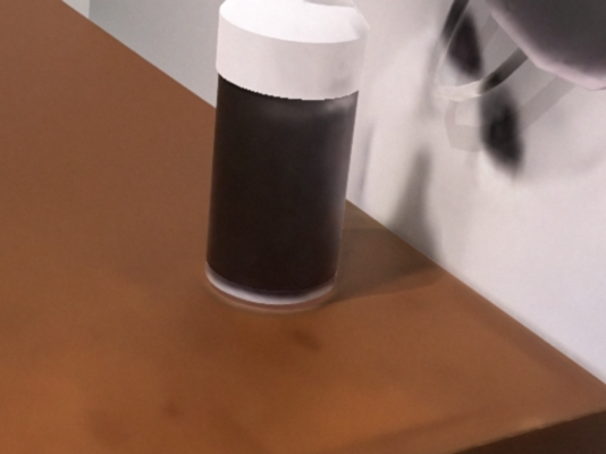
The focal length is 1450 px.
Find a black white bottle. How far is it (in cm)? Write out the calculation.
Pixel: (301, 74)
Edge pixels: (213, 145), (350, 154)
Size in pixels = √((350 - 213)² + (154 - 145)²) = 137 px
True size ≈ 4.6 cm
Depth = focal length × true size / size in pixels = 1450 × 4.6 / 137 = 48.7 cm
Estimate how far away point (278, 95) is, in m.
0.467
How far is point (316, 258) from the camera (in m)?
0.508
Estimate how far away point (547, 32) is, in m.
0.169
